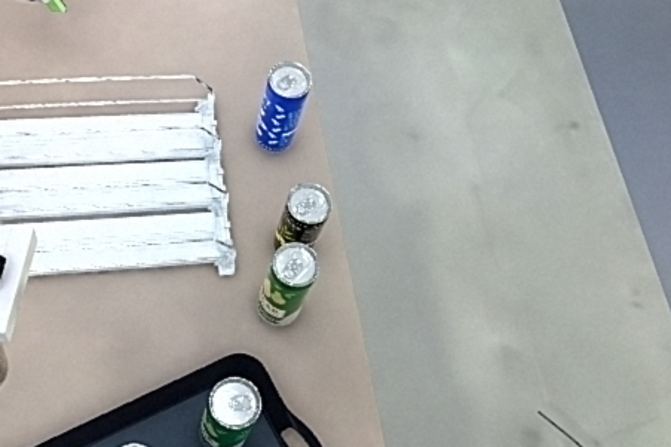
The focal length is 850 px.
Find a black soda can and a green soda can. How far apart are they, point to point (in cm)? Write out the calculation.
Black soda can: at (302, 210), depth ≈ 97.3 cm
Green soda can: at (217, 432), depth ≈ 86.2 cm
Gap in the image plane ≈ 24.5 cm
Depth gap = 97.3 - 86.2 = 11.1 cm
Distance = √(gap in the image plane² + depth gap²) = √(24.5² + 11.1²) = 26.9 cm
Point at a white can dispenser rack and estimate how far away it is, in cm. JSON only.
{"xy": [109, 196], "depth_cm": 106.0}
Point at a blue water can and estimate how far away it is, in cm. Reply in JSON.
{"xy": [294, 85], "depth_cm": 102.6}
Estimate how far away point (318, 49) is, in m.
2.370
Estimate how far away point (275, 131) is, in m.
1.082
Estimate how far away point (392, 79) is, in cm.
236.5
